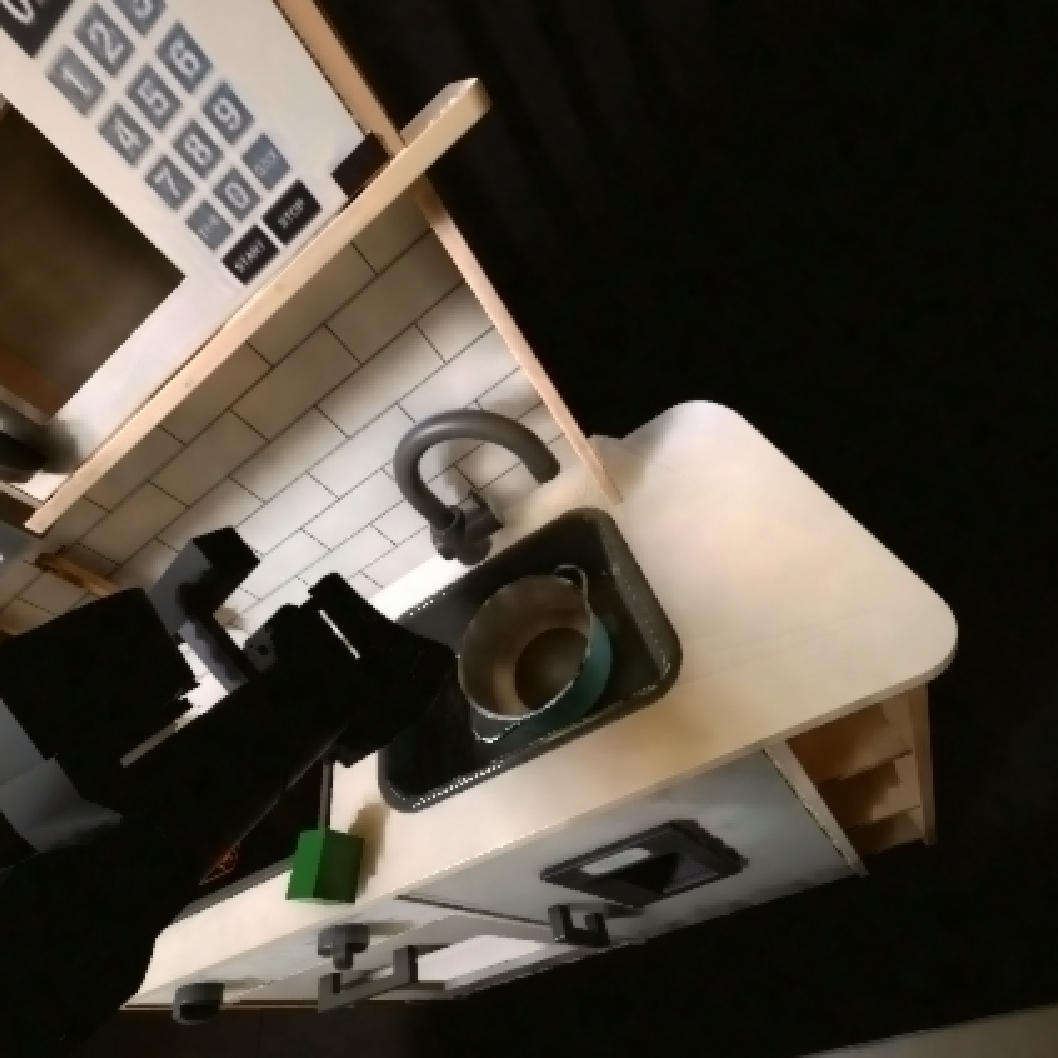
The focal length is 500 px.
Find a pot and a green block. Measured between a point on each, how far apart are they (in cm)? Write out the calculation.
Pot: pixel (551, 651), depth ≈ 42.8 cm
Green block: pixel (328, 864), depth ≈ 32.6 cm
Difference across the image ≈ 19.9 cm
Depth difference = 42.8 - 32.6 = 10.2 cm
Total distance = √(difference across the image² + depth difference²) = √(19.9² + 10.2²) = 22.4 cm
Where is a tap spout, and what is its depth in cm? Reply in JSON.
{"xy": [511, 436], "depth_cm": 33.7}
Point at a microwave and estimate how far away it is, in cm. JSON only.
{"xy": [93, 166], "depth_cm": 20.1}
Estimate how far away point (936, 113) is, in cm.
91.2
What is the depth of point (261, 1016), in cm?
96.3
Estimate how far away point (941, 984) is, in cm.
51.9
